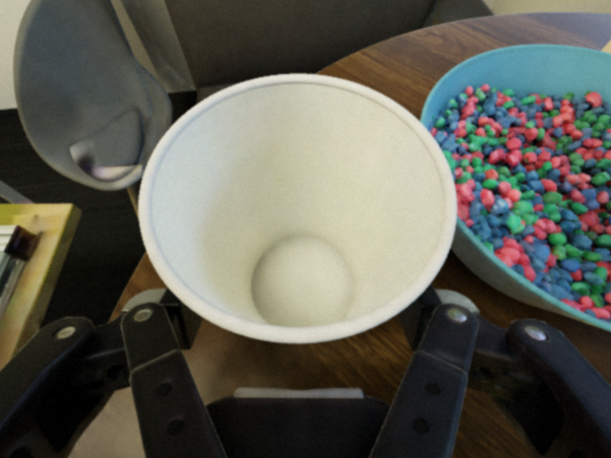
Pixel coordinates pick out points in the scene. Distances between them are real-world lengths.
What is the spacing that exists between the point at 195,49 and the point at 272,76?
3.987 ft

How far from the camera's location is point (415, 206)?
0.105 meters

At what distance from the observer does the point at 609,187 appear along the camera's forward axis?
185mm

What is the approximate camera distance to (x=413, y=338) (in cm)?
10.7

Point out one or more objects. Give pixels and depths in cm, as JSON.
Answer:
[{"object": "chair", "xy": [98, 131], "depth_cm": 100.7}, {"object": "paper cup", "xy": [350, 215], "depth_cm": 15.8}]

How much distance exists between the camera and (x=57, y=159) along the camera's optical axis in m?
0.979

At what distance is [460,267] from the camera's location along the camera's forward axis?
195 millimetres

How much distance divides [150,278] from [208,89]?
3.890ft

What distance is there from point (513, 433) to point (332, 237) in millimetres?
130

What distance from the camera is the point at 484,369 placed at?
9.1 centimetres

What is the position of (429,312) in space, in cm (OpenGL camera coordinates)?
(3.9, -2.6, -10.0)

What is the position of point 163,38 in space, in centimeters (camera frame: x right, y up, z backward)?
(-70.4, 94.9, -147.6)

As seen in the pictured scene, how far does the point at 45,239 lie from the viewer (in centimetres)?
44.7

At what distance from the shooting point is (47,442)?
7.6 centimetres

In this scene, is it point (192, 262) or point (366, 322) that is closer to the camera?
point (366, 322)

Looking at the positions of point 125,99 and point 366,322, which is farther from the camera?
point 125,99

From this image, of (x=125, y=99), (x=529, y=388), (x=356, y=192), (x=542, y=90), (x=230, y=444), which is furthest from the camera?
(x=125, y=99)

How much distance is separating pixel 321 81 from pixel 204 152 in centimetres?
4.8
